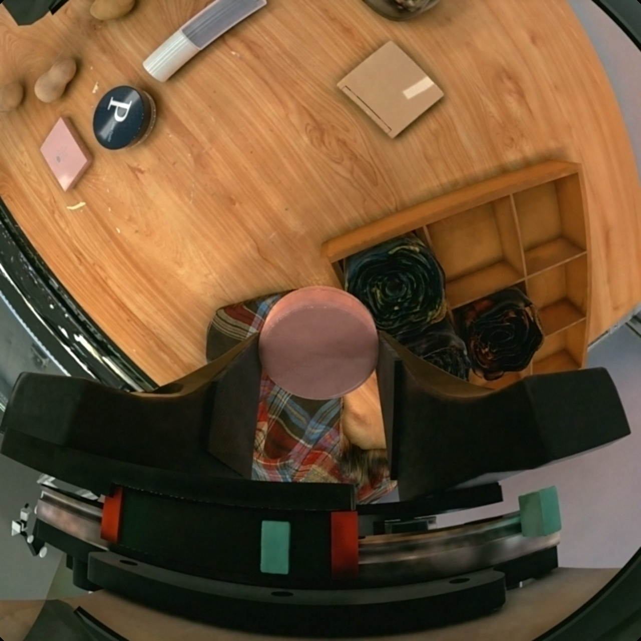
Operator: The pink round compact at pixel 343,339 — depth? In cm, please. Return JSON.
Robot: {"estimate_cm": 13.3}
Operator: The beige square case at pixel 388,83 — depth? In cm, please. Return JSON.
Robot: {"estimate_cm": 20.1}
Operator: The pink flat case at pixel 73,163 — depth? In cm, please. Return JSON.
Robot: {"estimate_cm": 22.9}
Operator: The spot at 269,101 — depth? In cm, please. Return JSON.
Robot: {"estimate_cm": 22.2}
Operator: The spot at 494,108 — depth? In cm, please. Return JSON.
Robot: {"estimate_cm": 21.0}
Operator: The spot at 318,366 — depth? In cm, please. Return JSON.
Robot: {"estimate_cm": 14.1}
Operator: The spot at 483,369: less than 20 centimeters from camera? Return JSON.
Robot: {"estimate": false}
